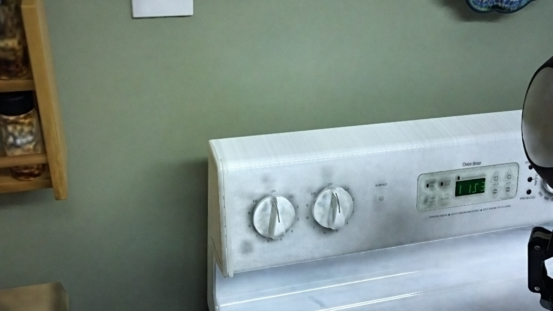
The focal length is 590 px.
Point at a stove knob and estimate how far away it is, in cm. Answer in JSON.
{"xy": [332, 204], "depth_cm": 69.9}
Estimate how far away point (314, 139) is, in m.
0.72
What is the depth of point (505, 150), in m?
0.77
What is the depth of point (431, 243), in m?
0.87
